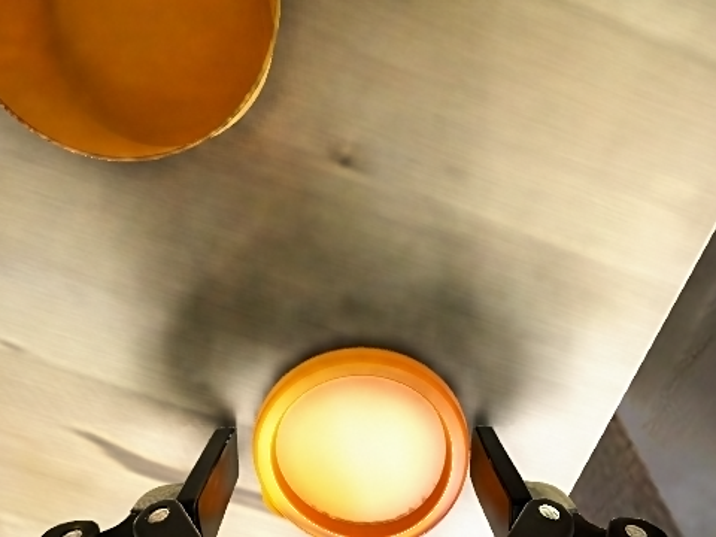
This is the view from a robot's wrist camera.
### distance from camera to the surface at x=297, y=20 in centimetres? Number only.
12.3

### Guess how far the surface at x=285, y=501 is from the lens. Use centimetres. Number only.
15.1

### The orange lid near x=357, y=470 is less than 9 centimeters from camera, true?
No

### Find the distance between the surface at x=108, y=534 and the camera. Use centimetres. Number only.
10.5

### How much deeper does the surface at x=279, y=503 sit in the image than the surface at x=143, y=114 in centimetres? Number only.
2.4

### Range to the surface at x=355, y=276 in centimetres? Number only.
14.0

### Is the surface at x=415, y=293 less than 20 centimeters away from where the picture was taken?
Yes

